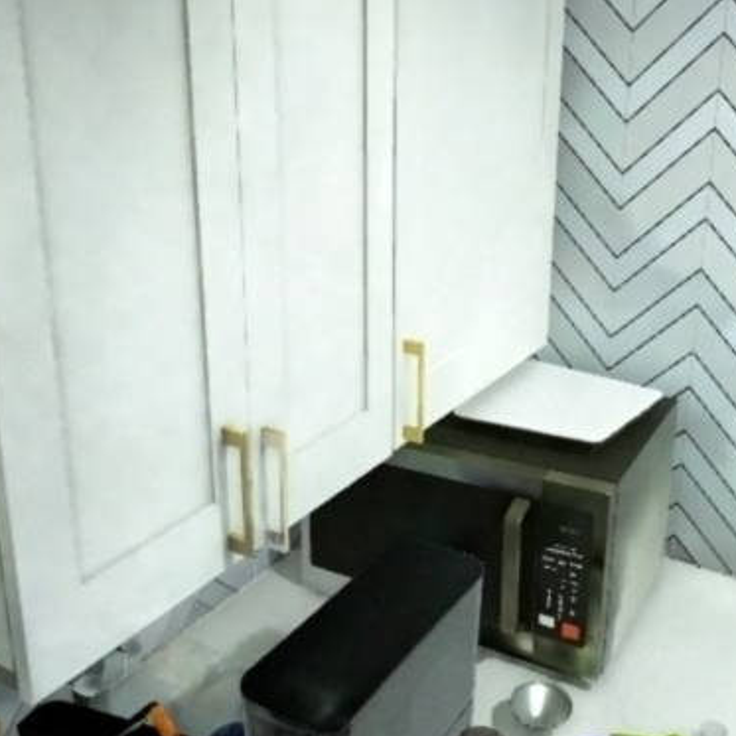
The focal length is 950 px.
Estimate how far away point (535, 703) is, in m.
1.36
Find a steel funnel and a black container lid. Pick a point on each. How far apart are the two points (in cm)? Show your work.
Steel funnel: at (537, 709), depth ~ 135.6 cm
Black container lid: at (354, 667), depth ~ 107.3 cm
Difference in the image plane ~ 29.9 cm
Depth difference = 135.6 - 107.3 = 28.3 cm
Straight-line distance = sqrt(difference in the image plane**2 + depth difference**2) = sqrt(29.9**2 + 28.3**2) = 41.2 cm
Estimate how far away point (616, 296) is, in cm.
168.5
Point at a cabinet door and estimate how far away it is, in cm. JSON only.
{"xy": [296, 330], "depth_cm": 110.9}
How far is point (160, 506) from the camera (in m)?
0.96
